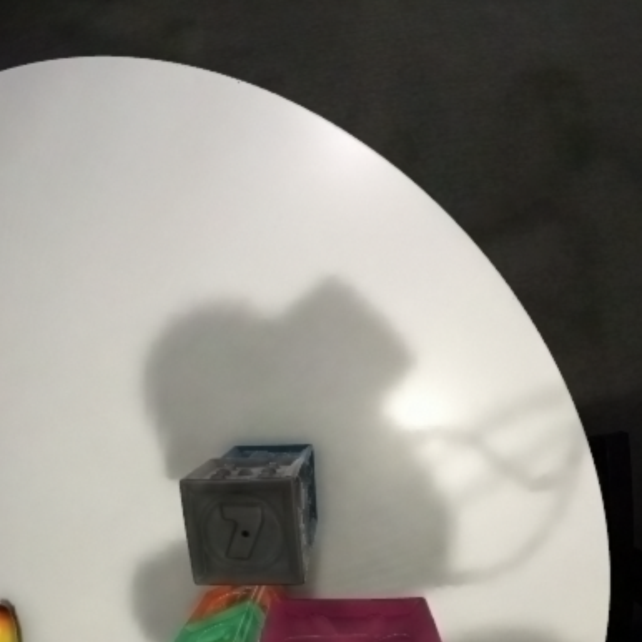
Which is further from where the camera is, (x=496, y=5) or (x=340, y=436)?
(x=496, y=5)

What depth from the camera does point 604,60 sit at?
3.515 feet

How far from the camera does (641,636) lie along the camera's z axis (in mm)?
961

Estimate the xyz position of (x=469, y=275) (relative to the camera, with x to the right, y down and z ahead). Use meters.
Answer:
(0.098, -0.030, 0.330)

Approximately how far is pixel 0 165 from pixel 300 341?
29.0cm

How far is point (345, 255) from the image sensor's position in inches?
13.21

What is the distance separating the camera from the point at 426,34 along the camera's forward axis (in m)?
1.10

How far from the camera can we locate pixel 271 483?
221 mm

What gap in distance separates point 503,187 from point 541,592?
0.93 meters

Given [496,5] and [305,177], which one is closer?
[305,177]

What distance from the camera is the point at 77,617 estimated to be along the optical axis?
32.8 cm

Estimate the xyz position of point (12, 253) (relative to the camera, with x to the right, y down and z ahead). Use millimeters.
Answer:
(-240, -54, 351)

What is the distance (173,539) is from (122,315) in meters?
0.16

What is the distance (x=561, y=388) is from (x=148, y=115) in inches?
13.91

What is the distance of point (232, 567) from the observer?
0.22m

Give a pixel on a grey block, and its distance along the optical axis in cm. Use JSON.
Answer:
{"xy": [265, 499], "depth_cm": 22.4}

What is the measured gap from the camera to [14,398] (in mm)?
343

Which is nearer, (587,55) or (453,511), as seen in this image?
(453,511)
